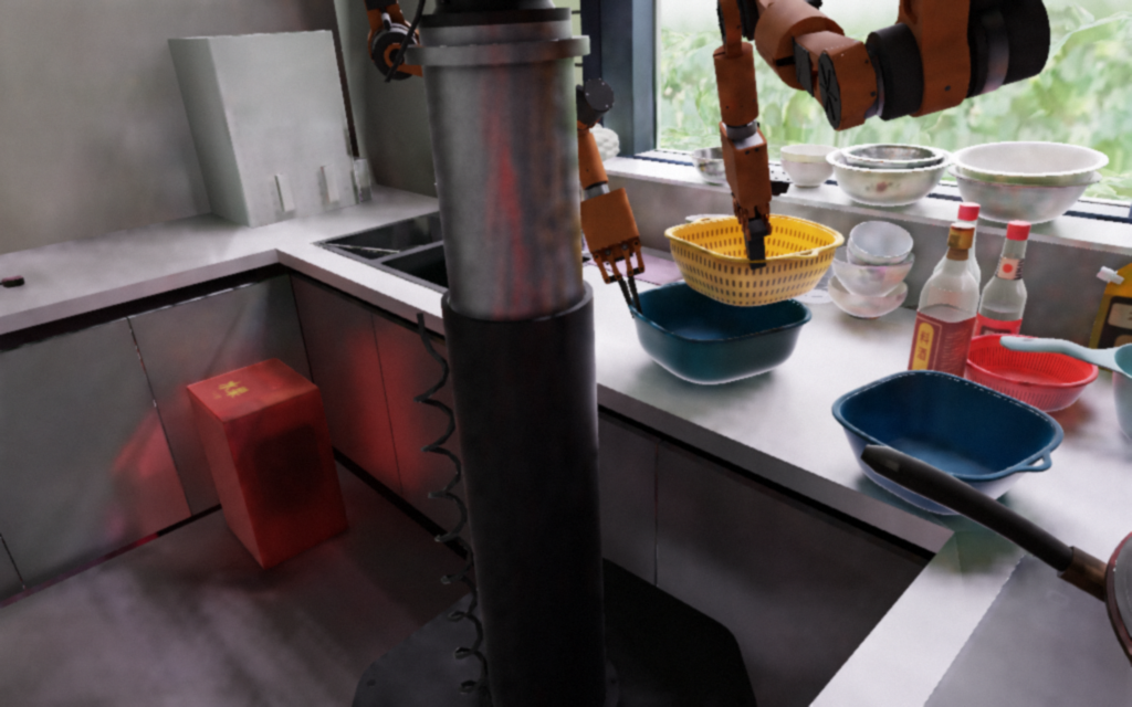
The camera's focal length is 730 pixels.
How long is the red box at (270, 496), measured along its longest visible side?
~499 millimetres
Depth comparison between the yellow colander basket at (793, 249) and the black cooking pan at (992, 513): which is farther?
the yellow colander basket
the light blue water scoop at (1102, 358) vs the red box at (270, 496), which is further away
the red box
